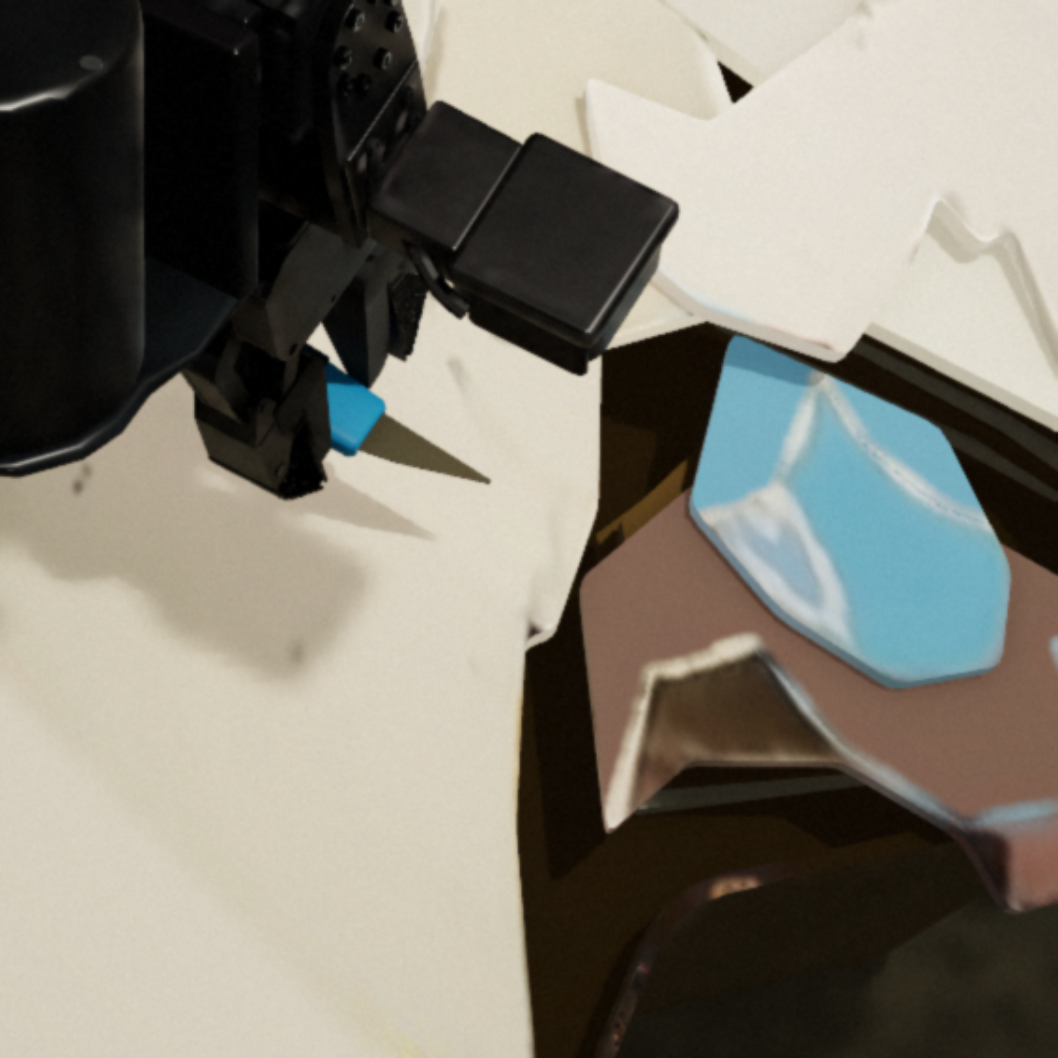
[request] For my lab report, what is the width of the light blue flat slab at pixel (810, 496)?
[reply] Maybe 13.1 cm.
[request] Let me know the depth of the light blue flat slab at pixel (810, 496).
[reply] It's about 92.9 cm away.
